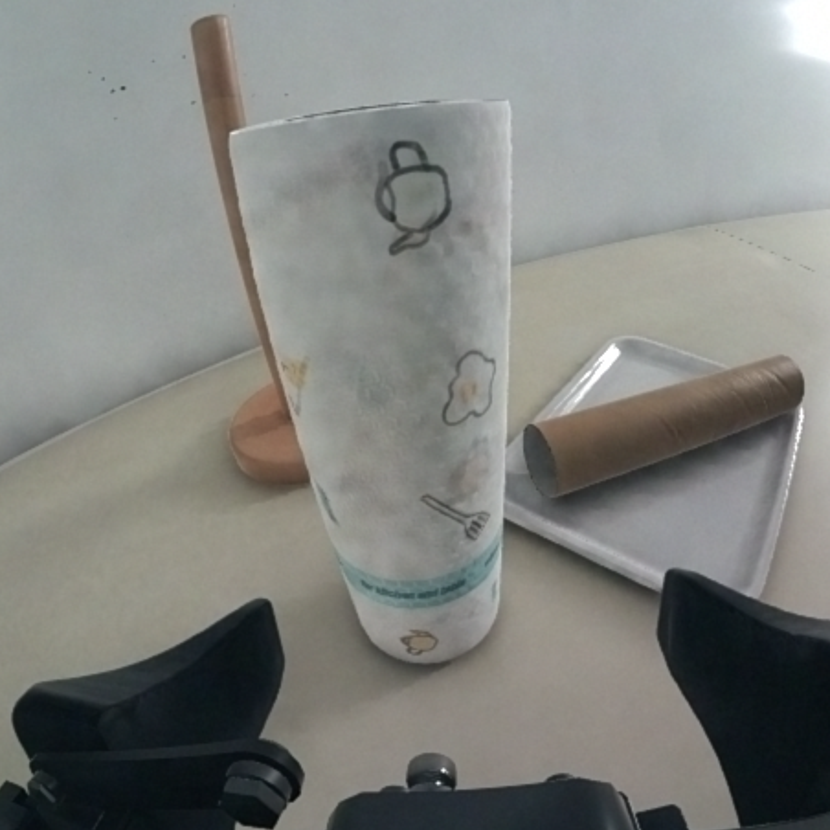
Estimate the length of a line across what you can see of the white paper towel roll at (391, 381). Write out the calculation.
True size ≈ 7.3 cm
Edge pixels: (280, 381), (508, 381)
Apparent size = 508 − 280 = 228 px
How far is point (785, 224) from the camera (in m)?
0.84
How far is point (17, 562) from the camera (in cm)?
30.9
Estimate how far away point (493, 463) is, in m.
0.18
